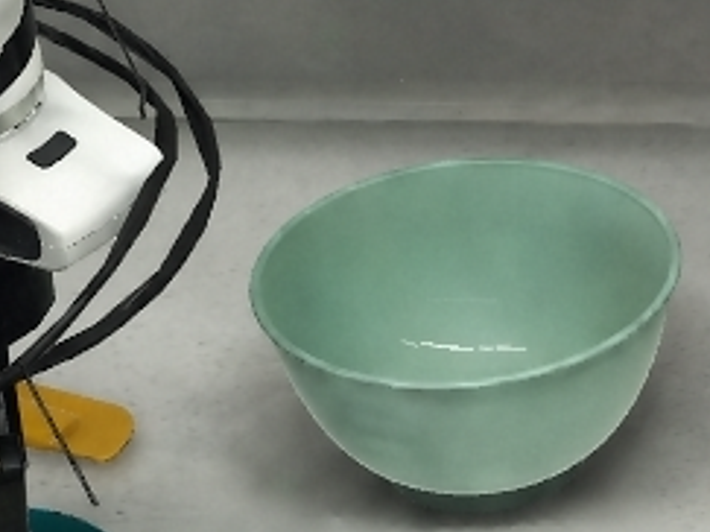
> Estimate the distance from the camera to the point at (77, 407). (in m)
3.45 metres
> What's nearer the camera in this picture, the point at (492, 24) or the point at (94, 214)?
The point at (94, 214)
> Depth of the green bowl at (483, 372) from the viewer? (in m)
3.43 metres
